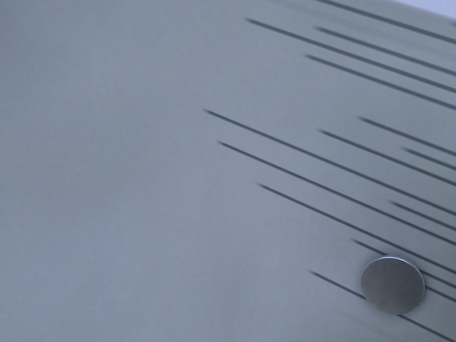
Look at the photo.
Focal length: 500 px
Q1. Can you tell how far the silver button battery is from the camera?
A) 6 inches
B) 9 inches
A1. A

